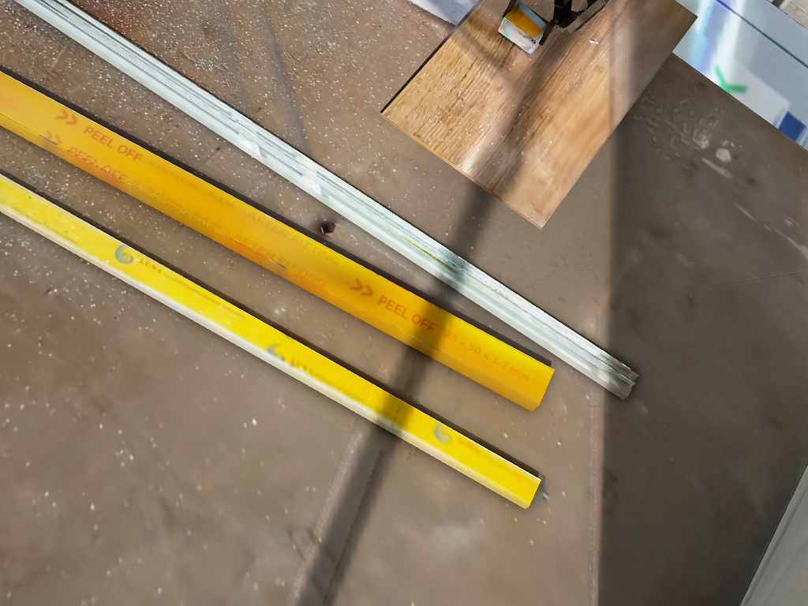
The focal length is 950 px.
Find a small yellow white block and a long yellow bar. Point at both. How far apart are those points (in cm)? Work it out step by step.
Small yellow white block: pixel (521, 31), depth ≈ 115.7 cm
Long yellow bar: pixel (471, 346), depth ≈ 109.2 cm
Offset in the image plane ≈ 38.4 cm
Depth offset = 115.7 - 109.2 = 6.5 cm
Total distance = √(offset in the image plane² + depth offset²) = √(38.4² + 6.5²) = 38.9 cm
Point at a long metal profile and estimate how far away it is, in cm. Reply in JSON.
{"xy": [575, 345], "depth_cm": 113.2}
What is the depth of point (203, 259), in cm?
109.6
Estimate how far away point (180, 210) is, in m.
1.084
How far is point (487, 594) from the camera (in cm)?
101.4
